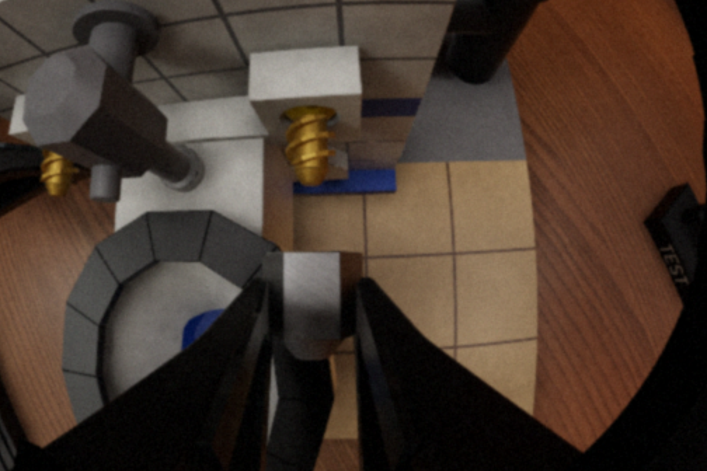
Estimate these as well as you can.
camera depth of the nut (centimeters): 8.7
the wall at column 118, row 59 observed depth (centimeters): 7.7
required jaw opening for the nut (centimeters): 2.1
